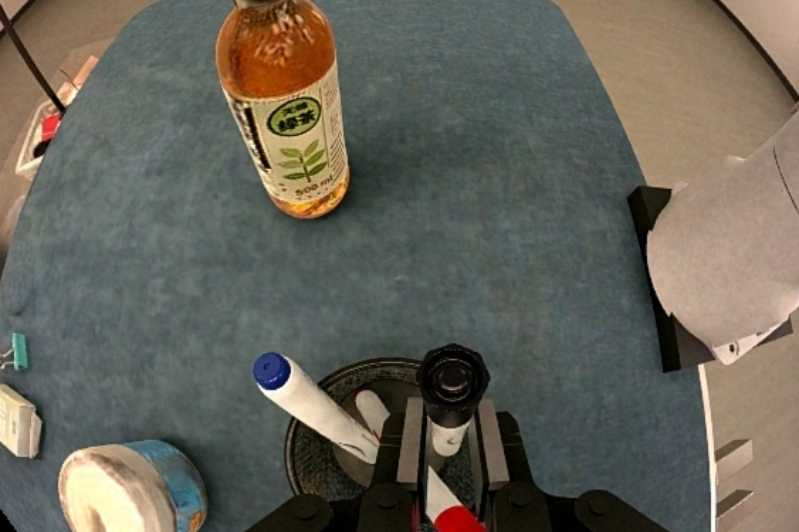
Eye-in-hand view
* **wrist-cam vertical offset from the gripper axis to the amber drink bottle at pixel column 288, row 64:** Up by 126 millimetres.
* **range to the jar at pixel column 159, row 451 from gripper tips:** 206 millimetres.
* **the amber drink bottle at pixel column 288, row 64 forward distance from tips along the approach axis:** 72 millimetres.
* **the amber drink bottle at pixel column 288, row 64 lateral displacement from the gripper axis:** Left by 72 millimetres.
